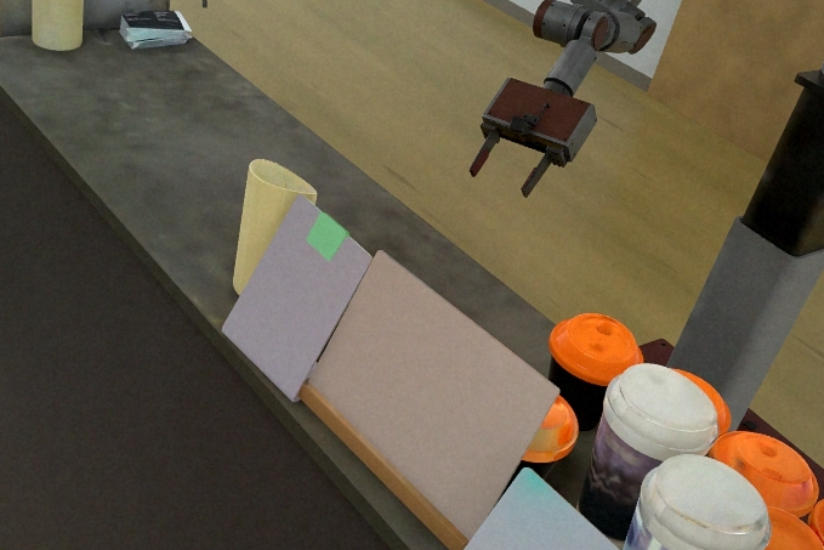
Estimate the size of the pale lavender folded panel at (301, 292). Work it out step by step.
Actual size ~ 16.0 cm
Endpoints: (258, 367), (340, 224)
Apparent size = sqrt((340 - 258)**2 + (367 - 224)**2) = 165 px
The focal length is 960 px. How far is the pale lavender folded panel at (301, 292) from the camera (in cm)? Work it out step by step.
Depth = focal length * actual size / apparent size = 960 * 16.0 / 165 = 93.1 cm
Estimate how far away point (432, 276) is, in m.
1.108
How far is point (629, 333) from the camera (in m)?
0.911
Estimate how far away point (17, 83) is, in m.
1.318
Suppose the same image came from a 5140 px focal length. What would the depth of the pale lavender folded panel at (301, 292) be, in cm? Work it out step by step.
Depth = focal length * actual size / apparent size = 5140 * 16.0 / 165 = 498.4 cm
